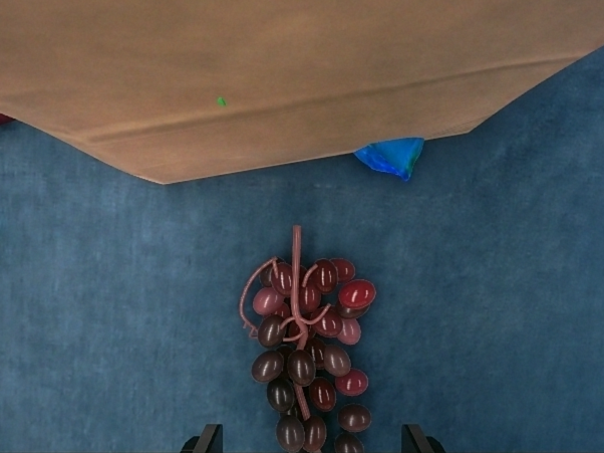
[request] Along the viewing direction, how far away is the dark red grapes seen at (292, 438)? (in mm) Write numbers in words.
[reply] Two hundred twenty-seven millimetres.
[request] Depth estimate for the point at (404, 306), please. (in mm) Write numbers in words.
[reply] Two hundred sixty-nine millimetres.
[request] How far does the blue pouch seen at (382, 161) lie from the point of view of this shot? (in mm) Write numbers in words.
[reply] Two hundred forty-nine millimetres.
[request] farther from camera: the point at (386, 309) than the point at (449, 50)?
[reply] Yes.
